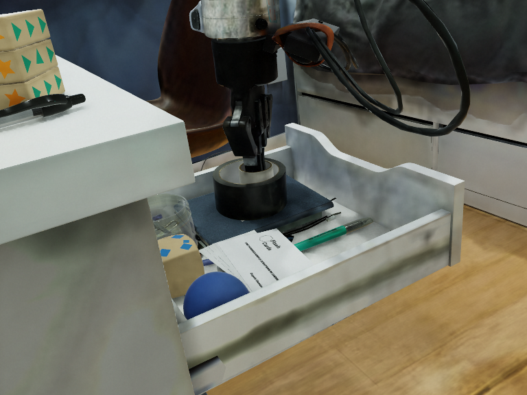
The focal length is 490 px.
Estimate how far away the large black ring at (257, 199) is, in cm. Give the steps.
Real size ≈ 9.4 cm
Edges: (214, 190), (286, 187)
Apparent size = √((286 − 214)² + (190 − 187)²) = 72 px
Distance = focal length × real size / apparent size = 490 × 9.4 / 72 = 64.0 cm
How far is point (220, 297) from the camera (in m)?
0.431
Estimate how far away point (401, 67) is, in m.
1.626
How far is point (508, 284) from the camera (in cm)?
125.4
